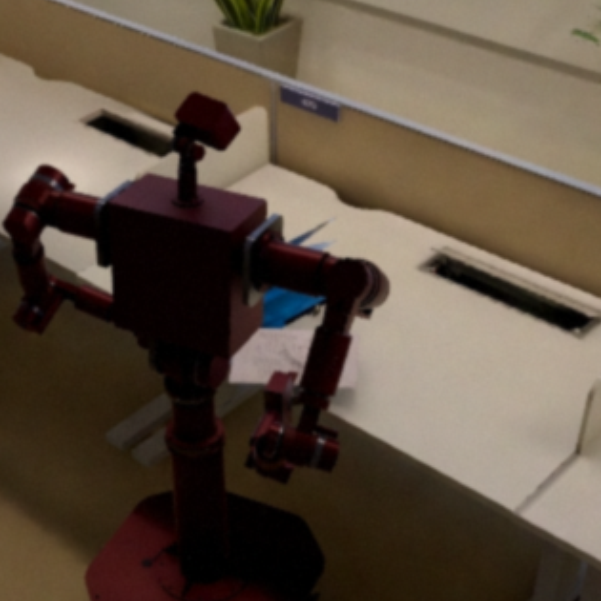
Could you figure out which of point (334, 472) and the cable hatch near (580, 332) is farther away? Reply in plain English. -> Seen from the camera, of point (334, 472) and the cable hatch near (580, 332) the further one is point (334, 472).
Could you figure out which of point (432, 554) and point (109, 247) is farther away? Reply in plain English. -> Seen from the camera, of point (432, 554) and point (109, 247) the further one is point (432, 554).
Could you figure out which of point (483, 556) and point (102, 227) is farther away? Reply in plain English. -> Seen from the camera, of point (483, 556) and point (102, 227) the further one is point (483, 556).
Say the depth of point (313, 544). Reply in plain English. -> Seen from the camera, point (313, 544) lies at a depth of 3.11 m.
